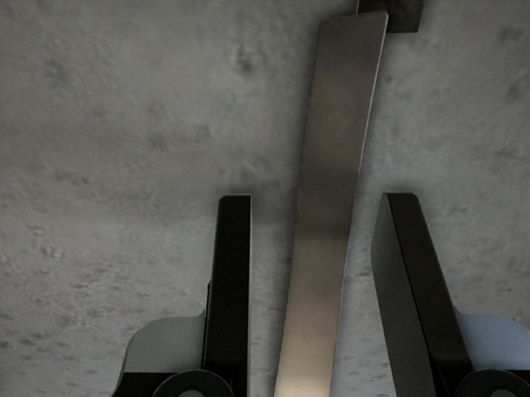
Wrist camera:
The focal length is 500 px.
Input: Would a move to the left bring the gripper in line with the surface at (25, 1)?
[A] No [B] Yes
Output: B
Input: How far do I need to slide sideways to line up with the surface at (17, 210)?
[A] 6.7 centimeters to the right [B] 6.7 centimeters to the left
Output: B
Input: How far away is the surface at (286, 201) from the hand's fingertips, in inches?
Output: 0.3 inches.
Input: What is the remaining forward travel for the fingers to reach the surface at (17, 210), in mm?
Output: 7 millimeters.
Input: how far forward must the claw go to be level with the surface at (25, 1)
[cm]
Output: 0.6 centimeters.
